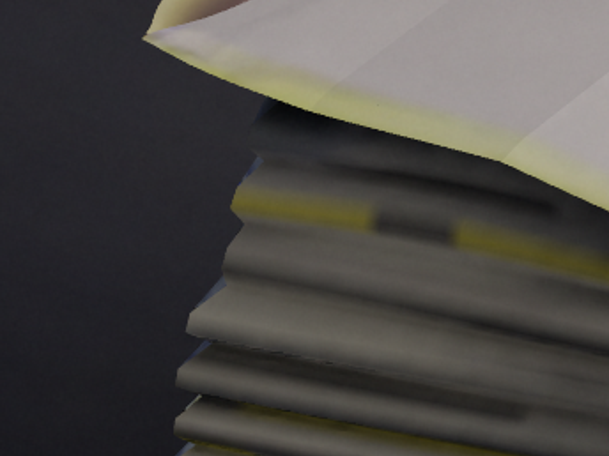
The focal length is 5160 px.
1. If you stretched a string from the point at [455, 375] straight to the point at [533, 80], how long would it be? Answer in m.
0.13 meters.
2. Give the depth of the point at [555, 59] relative to the camera. Answer in m.
2.16 meters.
3. Tell me how far into the scene the point at [455, 375] sits, measured from the camera. Answer in m.
2.18 meters.
4. what is distance of the point at [193, 363] to the camera
Answer in m.
2.24 meters.
5. If I'm looking through this camera, how far away is the point at [266, 313]? Answer in m.
2.21 meters.
6. Tell me how far into the scene the point at [369, 260] sits, measured from the camera. Answer in m.
2.19 meters.
7. Could you estimate how far the point at [480, 170] is from the camera? Answer in m.
2.14 meters.
